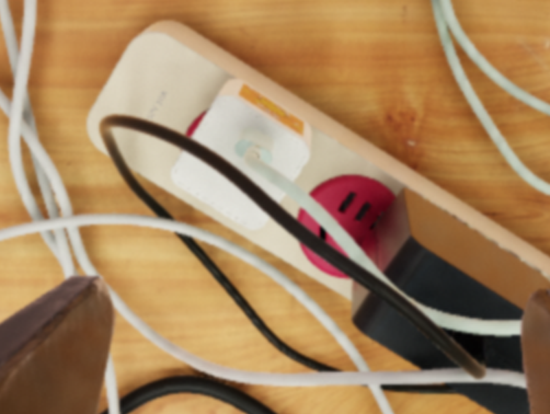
Operator: Checking: how far is the spot at pixel [195, 265] from my camera right now?
Robot: 0.362 metres from the camera.
Operator: Checking: how far is the spot at pixel [481, 300] from my camera right now?
Robot: 0.258 metres from the camera.
Operator: Checking: how far is the spot at pixel [341, 256] from my camera right now?
Robot: 0.210 metres from the camera.
Operator: Checking: how far is the spot at pixel [87, 155] from my camera right now?
Robot: 0.352 metres from the camera.
Operator: Checking: how far is the spot at pixel [304, 6] from my camera right now?
Robot: 0.331 metres from the camera.
Operator: Checking: how far is the spot at pixel [87, 28] from my camera right now?
Robot: 0.338 metres from the camera.
Operator: From where this photo was taken, how far away is the spot at pixel [76, 383]?
Robot: Its depth is about 0.136 metres.
